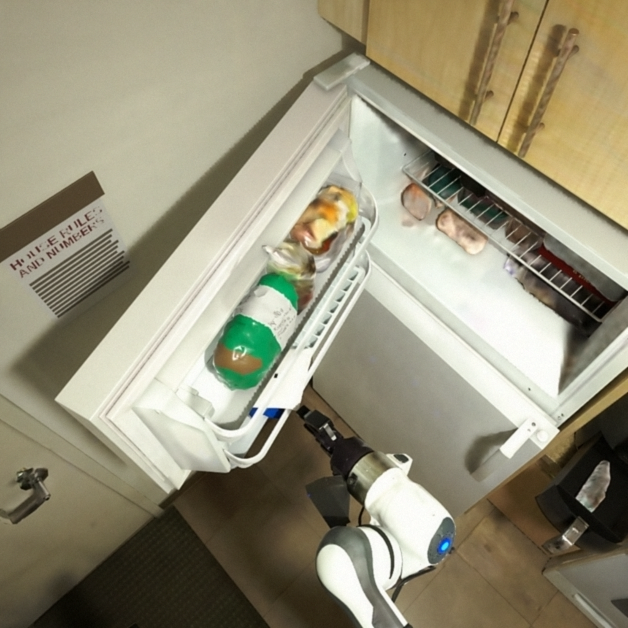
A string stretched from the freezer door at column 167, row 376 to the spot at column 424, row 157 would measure 94cm.
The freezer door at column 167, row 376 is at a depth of 88cm.
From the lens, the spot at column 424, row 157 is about 149cm away.
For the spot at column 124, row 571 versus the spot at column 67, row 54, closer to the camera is the spot at column 67, row 54.
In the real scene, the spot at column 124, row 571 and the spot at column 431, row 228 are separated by 176cm, point to point.
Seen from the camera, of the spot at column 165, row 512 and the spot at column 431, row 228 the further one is the spot at column 165, row 512.
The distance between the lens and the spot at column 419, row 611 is 216cm.
